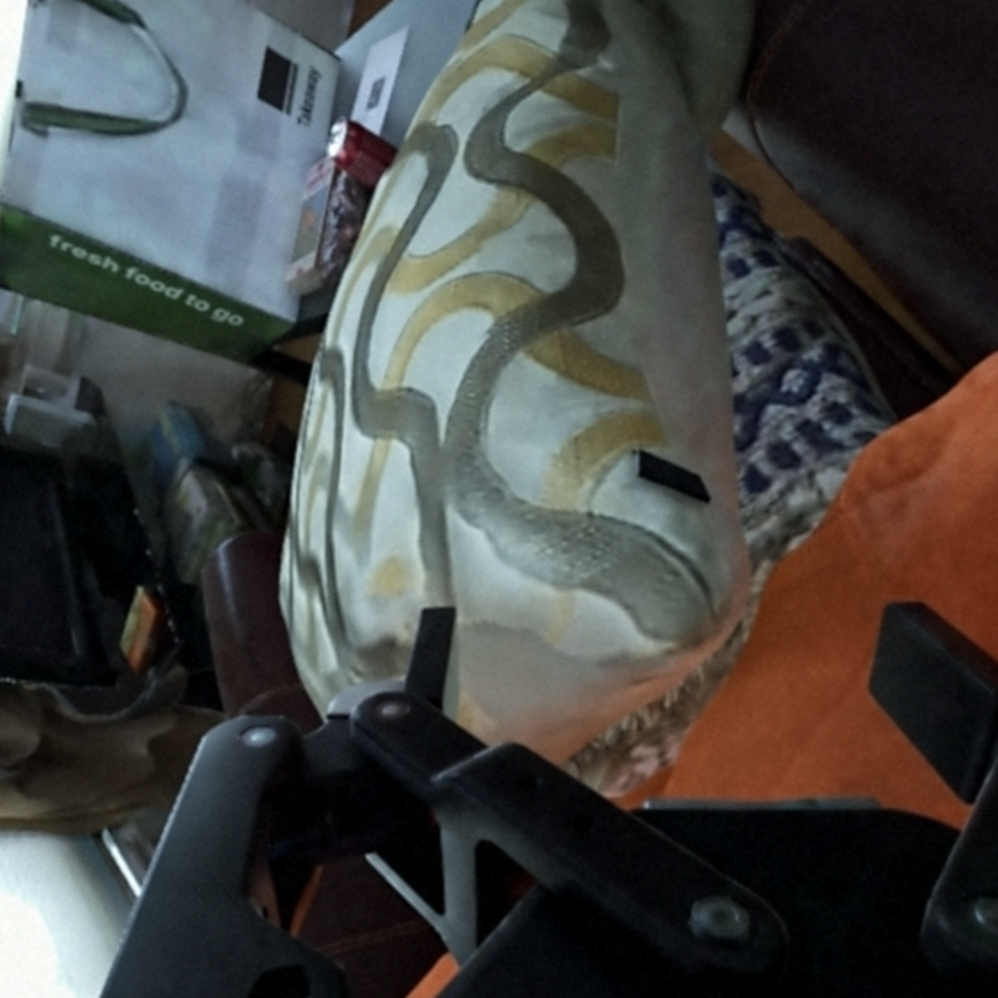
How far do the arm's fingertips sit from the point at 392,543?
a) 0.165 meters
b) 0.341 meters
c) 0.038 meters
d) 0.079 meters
a) 0.165 meters
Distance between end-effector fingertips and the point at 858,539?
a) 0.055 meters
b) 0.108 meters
b) 0.108 meters
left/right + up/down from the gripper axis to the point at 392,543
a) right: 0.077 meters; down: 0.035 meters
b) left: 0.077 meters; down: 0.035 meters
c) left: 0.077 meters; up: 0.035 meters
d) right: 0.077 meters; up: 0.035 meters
b) left: 0.077 meters; down: 0.035 meters
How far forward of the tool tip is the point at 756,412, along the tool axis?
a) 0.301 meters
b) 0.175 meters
a) 0.301 meters
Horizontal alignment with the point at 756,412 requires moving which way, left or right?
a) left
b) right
b) right
